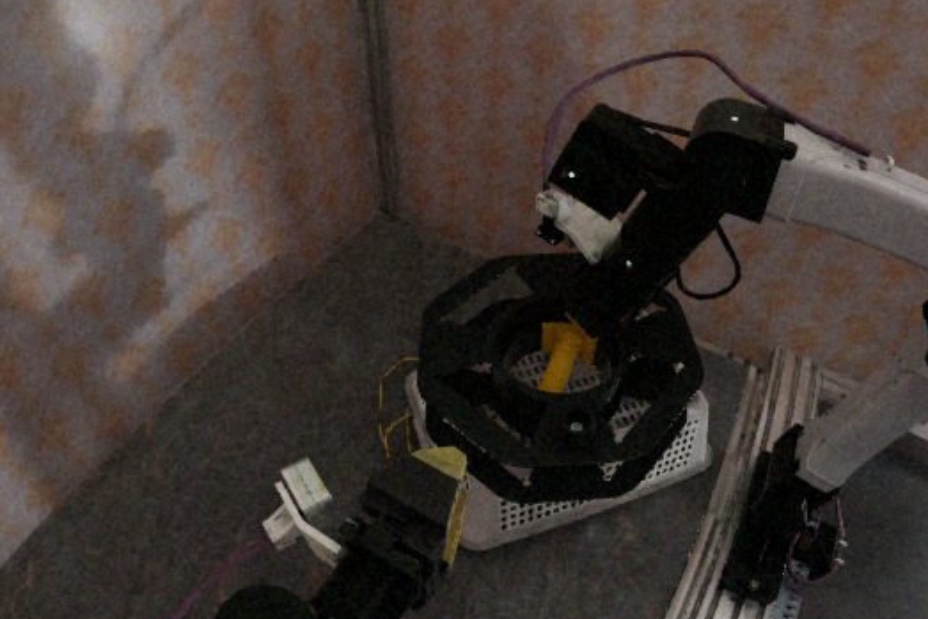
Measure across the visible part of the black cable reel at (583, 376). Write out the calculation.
Real size ≈ 25.6 cm
Edge pixels: (417, 383), (704, 371)
Size in the image = √((704 − 417)² + (383 − 371)²) = 287 px
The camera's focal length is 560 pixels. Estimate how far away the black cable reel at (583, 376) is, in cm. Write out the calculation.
Distance = focal length × real size ÷ size in the image = 560 × 25.6 ÷ 287 = 50.0 cm
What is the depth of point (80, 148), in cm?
48.6
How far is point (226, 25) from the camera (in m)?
0.586
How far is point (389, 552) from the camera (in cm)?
31.0
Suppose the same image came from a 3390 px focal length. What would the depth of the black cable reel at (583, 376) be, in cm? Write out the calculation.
Distance = focal length × real size ÷ size in the image = 3390 × 25.6 ÷ 287 = 302.4 cm
